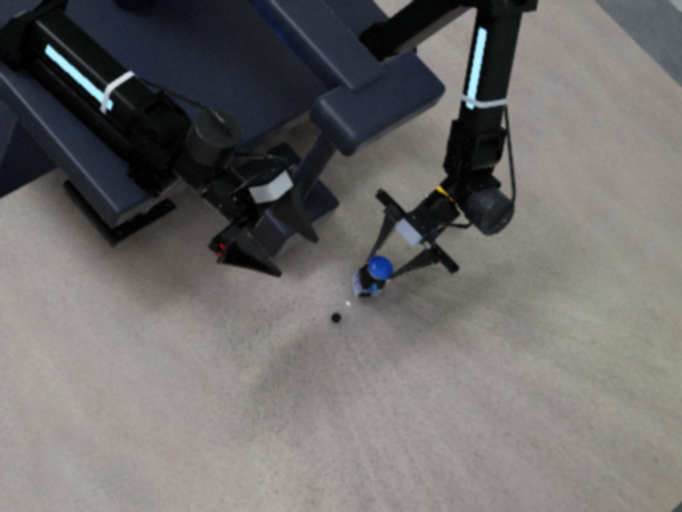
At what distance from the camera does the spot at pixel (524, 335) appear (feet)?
About 7.4 feet
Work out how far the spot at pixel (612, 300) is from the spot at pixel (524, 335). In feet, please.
About 0.7 feet
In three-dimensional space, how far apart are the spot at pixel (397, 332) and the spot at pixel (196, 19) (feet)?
About 1.9 feet
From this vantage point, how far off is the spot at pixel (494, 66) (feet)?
About 6.4 feet
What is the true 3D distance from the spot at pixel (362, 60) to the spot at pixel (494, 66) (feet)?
About 0.6 feet
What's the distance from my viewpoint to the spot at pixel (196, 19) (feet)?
About 6.9 feet
